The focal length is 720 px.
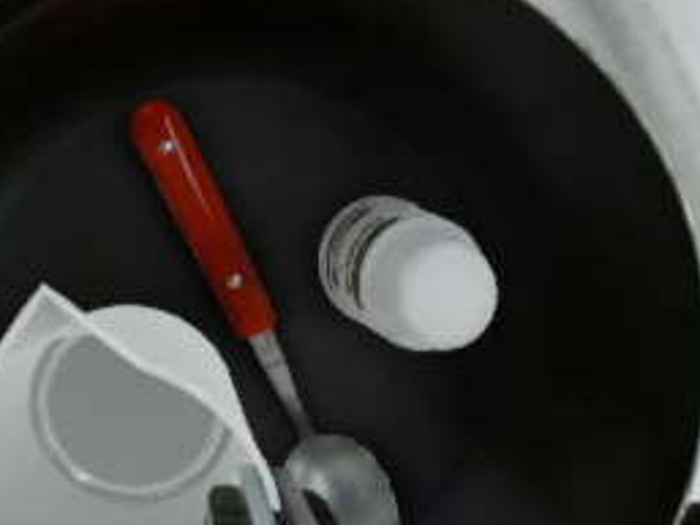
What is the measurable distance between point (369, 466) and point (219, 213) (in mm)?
108

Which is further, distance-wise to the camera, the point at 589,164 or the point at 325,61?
the point at 325,61

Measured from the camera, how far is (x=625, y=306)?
21.5 centimetres

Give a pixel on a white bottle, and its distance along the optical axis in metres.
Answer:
(412,289), 0.190 metres

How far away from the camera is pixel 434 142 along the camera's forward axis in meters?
0.258

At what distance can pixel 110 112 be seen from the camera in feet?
0.766

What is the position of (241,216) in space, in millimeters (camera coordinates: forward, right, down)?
(248, -37, -16)

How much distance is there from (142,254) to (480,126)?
0.124 meters

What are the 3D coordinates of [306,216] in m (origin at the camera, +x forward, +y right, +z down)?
(0.254, -0.015, -0.016)

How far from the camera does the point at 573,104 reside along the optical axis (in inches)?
7.29

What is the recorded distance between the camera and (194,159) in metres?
0.231

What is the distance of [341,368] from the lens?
263 millimetres

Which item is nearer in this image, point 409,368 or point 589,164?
point 589,164

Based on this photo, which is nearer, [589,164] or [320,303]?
[589,164]

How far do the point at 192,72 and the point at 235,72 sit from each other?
15mm

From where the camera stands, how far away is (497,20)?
0.563 feet

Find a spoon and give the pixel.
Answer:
[333,458]

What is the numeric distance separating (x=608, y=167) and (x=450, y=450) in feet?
0.443

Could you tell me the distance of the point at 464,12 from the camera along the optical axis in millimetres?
177
